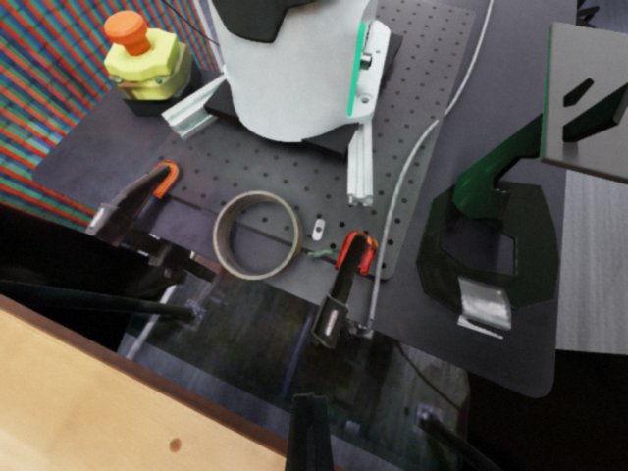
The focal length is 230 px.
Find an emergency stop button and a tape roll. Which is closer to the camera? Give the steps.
Emergency stop button: pixel (146, 86), depth ≈ 27.6 cm
Tape roll: pixel (225, 223), depth ≈ 23.2 cm
Comparison: 23.2 < 27.6
Closer to the camera: tape roll
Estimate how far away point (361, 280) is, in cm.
23.2
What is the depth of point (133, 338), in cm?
101.1
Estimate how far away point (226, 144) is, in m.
0.283
